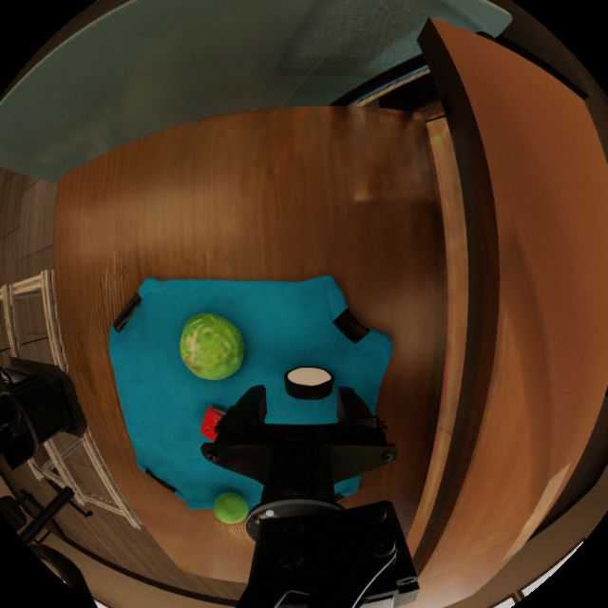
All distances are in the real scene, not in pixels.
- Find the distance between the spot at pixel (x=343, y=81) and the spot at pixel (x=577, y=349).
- 533 millimetres
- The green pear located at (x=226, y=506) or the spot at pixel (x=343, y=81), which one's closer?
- the green pear located at (x=226, y=506)
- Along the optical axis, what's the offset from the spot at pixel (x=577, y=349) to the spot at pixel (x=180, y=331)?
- 123 millimetres
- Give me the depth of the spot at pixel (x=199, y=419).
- 235 millimetres
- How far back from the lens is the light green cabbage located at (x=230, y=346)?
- 206 millimetres
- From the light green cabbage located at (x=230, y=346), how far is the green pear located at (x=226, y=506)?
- 200 millimetres
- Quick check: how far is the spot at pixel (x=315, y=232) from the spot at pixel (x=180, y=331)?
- 158 millimetres
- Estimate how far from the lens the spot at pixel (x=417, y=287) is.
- 223 millimetres
